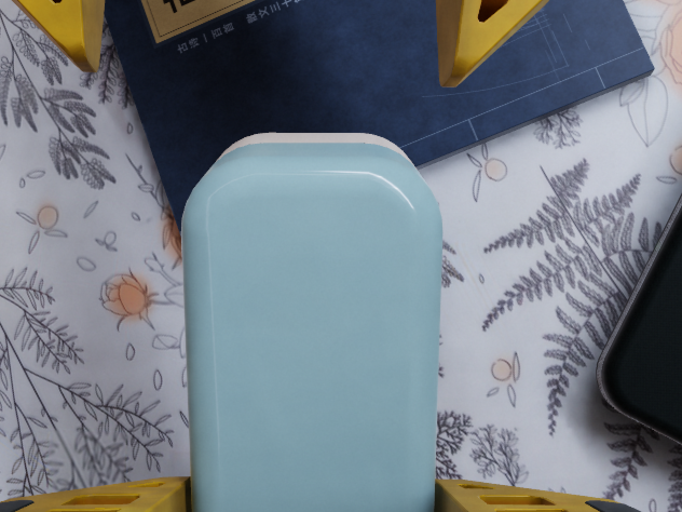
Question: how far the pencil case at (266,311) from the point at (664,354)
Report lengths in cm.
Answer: 18.0cm

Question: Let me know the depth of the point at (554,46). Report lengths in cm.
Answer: 31.3cm

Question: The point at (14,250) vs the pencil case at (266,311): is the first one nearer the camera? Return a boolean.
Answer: False

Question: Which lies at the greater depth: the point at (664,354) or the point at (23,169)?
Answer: The point at (23,169)

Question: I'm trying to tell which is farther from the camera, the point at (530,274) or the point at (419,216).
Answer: The point at (530,274)

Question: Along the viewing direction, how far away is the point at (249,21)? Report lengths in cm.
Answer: 33.3cm

